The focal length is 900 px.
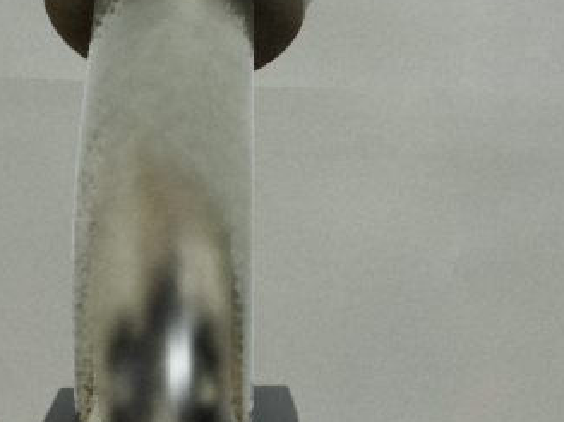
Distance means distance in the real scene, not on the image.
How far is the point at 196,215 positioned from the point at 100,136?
1.3cm

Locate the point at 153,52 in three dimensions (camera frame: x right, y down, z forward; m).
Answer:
(-0.013, -0.016, 0.090)

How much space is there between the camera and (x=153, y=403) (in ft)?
0.283

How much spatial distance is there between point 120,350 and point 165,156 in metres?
0.019

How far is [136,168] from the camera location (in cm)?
8.5

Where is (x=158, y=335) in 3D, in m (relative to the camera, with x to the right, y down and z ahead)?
(-0.012, 0.012, 0.085)

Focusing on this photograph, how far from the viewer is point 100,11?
0.098m

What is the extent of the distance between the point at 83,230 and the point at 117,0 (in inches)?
1.03

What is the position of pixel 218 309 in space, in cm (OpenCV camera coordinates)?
(-0.6, 0.9, 8.7)

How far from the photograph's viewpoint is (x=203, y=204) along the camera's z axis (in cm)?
8.6

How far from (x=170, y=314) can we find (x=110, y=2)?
3.6cm

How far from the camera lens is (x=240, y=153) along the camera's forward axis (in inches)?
3.57

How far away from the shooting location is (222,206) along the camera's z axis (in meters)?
0.087

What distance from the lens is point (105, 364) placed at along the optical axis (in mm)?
86

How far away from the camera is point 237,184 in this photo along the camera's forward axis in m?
0.089

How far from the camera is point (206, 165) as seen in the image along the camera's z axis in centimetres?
8.7
